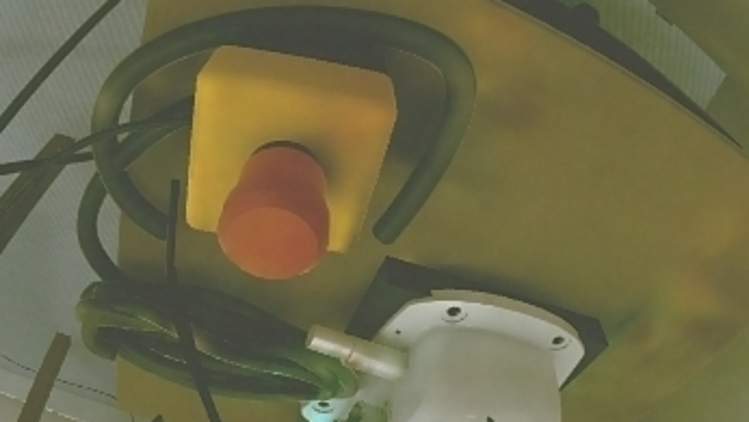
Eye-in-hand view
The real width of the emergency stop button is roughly 0.073 m.
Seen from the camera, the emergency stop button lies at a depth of 0.161 m.
